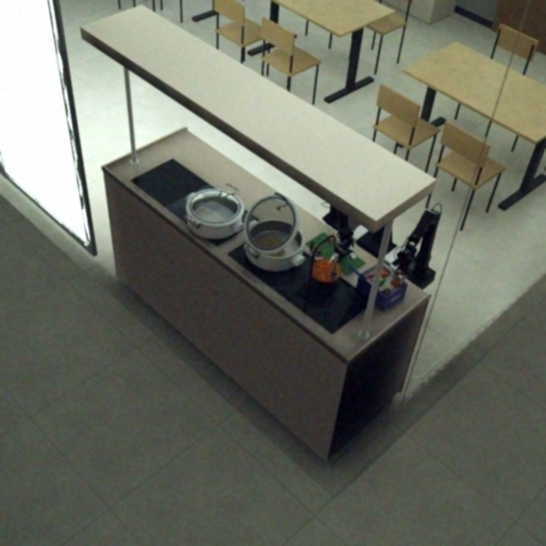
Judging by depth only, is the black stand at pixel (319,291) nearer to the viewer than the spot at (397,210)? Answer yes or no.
no
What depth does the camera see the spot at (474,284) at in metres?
5.48 m
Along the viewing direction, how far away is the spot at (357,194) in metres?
3.10 m
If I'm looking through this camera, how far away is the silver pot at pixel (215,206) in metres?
4.25 m
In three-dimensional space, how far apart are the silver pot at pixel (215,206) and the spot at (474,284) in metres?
2.24 m
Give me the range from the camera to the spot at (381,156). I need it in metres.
3.30 m
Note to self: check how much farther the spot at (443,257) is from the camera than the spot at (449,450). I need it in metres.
1.19 m
